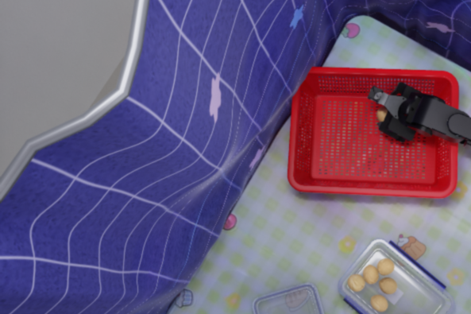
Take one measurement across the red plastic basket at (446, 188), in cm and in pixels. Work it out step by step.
Real span ~ 26.9 cm
Edges: (371, 195), (375, 68)
Span in the image = sqrt((375 - 371)**2 + (195 - 68)**2) = 127 px
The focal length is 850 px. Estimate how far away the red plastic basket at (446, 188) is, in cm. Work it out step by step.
Depth = focal length * real span / span in the image = 850 * 26.9 / 127 = 180.0 cm
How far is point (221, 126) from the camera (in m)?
1.27
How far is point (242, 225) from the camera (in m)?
1.88
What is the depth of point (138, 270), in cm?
134.8
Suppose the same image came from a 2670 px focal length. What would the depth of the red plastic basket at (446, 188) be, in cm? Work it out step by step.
Depth = focal length * real span / span in the image = 2670 * 26.9 / 127 = 565.5 cm
